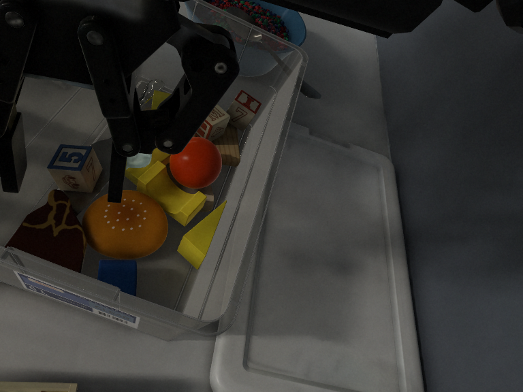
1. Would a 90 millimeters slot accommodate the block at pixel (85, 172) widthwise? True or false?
True
